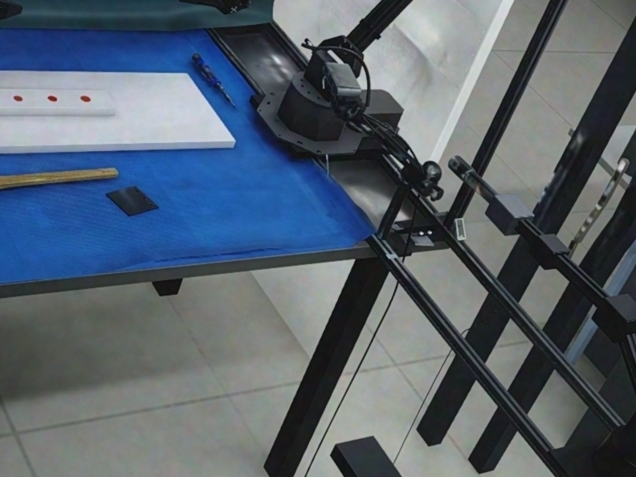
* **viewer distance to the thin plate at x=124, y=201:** 2.0m
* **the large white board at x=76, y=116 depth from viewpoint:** 2.1m
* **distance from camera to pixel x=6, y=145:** 2.0m
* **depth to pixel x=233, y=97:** 2.4m
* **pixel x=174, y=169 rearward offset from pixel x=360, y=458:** 0.3m
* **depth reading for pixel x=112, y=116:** 2.1m
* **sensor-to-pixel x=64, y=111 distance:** 2.1m
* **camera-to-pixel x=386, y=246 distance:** 2.1m
